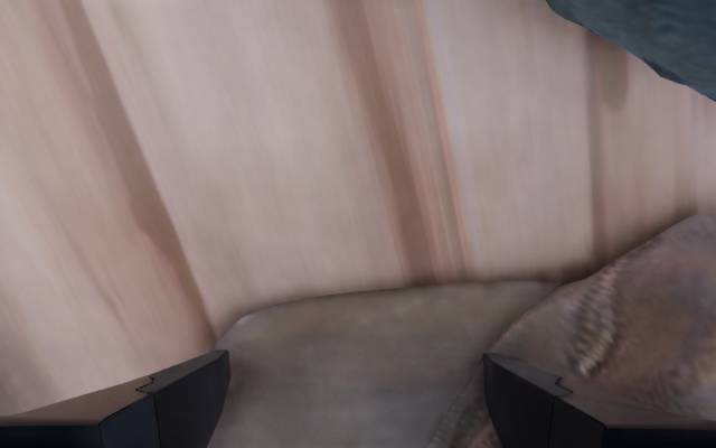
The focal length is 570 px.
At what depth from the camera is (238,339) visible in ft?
0.628

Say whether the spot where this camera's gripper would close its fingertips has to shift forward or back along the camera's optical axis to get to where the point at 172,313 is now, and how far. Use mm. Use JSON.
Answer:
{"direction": "forward", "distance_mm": 22}

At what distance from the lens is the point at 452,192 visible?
182mm

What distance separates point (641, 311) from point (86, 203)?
17.5cm

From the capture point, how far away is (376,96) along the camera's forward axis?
0.170 meters

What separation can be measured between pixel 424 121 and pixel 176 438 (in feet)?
0.364

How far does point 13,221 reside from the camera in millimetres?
187

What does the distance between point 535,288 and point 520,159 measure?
1.75 inches

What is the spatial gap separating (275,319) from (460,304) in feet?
0.204

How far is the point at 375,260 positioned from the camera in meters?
0.193

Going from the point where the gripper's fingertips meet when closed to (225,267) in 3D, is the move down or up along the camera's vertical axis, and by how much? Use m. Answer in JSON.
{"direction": "up", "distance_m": 0.030}

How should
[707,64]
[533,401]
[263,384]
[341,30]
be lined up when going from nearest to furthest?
1. [707,64]
2. [533,401]
3. [341,30]
4. [263,384]

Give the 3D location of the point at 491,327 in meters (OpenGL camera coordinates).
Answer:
(0.043, -0.034, -0.184)

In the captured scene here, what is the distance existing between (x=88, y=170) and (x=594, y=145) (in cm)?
15.8

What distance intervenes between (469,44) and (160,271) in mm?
124

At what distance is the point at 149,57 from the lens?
16.5cm

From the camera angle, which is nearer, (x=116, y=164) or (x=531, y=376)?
(x=531, y=376)

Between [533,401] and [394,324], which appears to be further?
[394,324]

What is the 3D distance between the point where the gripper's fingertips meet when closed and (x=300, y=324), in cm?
2.4

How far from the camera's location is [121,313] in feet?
0.660

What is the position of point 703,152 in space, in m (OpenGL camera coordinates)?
(0.107, 0.022, -0.177)

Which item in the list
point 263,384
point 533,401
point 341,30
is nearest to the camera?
point 533,401

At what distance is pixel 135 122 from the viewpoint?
17.3cm

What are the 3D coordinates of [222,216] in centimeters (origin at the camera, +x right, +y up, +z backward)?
(-4.4, 0.2, -18.6)

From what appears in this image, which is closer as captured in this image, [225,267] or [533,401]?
[533,401]

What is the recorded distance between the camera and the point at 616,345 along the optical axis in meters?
0.169

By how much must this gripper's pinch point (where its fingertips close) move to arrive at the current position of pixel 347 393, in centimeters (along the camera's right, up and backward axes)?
(-0.3, -0.9, 0.0)
